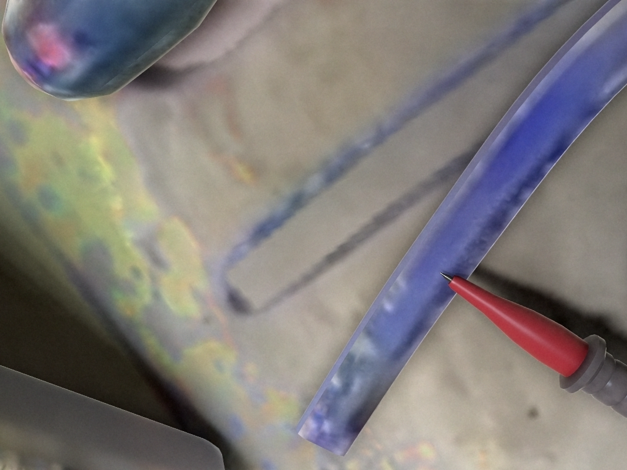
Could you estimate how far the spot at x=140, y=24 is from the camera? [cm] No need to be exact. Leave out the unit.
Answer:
15
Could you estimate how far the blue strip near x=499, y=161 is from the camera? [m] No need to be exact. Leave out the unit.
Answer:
0.18
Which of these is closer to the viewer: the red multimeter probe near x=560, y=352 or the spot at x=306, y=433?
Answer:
red multimeter probe near x=560, y=352
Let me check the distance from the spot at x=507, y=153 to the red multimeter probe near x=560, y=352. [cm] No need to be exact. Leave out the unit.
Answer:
5
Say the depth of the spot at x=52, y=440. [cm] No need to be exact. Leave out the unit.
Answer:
17
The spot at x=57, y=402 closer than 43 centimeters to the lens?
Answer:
Yes
